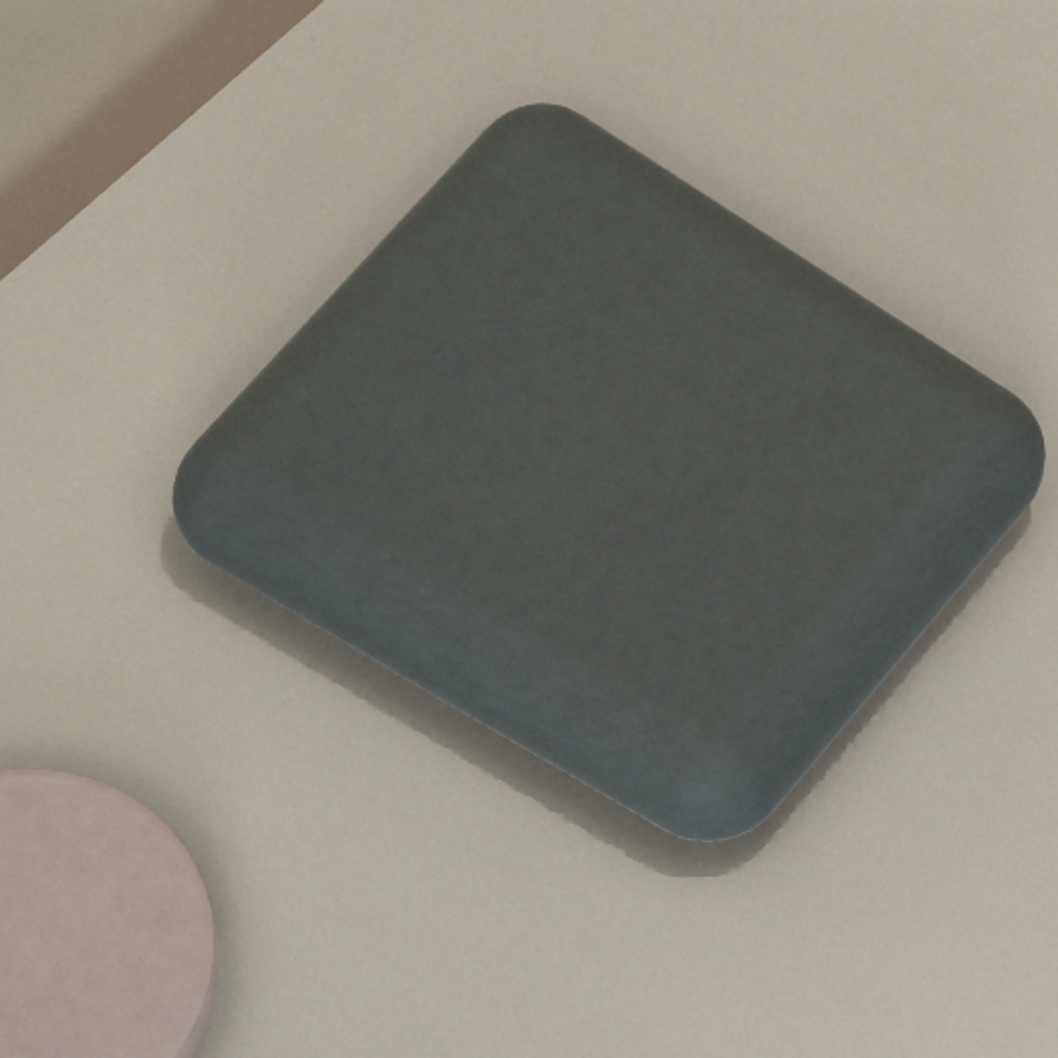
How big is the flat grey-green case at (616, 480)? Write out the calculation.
Physical size ≈ 11.7 cm
Edges: (330, 296), (897, 662)
Apparent size = √((897 − 330)² + (662 − 296)²) = 675 px
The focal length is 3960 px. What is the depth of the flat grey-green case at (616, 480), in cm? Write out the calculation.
Distance from the camera = focal length × physical size ÷ apparent size = 3960 × 11.7 ÷ 675 = 68.6 cm
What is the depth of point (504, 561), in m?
0.658
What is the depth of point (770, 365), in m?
0.675
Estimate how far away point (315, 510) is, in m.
0.663
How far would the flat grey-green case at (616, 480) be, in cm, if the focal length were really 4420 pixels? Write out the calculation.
Distance from the camera = focal length × physical size ÷ apparent size = 4420 × 11.7 ÷ 675 = 76.6 cm
